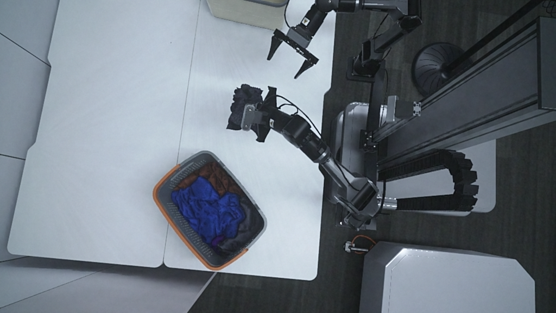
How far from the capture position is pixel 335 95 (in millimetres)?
2220

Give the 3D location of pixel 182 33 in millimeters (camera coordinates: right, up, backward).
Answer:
(-411, 528, -1460)

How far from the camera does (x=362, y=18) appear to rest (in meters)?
2.31

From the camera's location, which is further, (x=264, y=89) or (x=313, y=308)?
(x=313, y=308)

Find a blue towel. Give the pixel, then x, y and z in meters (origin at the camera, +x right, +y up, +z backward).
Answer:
[219, 212], at (-0.228, -0.217, -1.307)

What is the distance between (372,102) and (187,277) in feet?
3.49

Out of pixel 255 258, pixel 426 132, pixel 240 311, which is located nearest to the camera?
pixel 426 132

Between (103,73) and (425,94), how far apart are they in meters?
1.88

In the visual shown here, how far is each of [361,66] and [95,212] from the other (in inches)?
47.03

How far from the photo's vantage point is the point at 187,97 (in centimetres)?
141.8

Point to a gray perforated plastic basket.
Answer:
[195,245]

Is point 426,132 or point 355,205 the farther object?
point 426,132

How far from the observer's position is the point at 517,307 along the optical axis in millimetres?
1565

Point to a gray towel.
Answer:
(226,249)

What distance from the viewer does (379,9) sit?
0.98 metres

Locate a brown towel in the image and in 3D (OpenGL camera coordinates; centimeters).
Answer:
(219, 176), at (-23.0, -7.7, -132.0)

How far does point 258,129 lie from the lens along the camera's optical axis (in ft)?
3.19

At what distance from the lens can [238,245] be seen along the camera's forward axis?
4.232ft

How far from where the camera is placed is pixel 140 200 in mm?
1346

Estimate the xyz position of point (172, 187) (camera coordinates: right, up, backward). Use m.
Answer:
(-0.404, -0.119, -1.295)

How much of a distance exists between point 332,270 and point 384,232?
0.40 metres
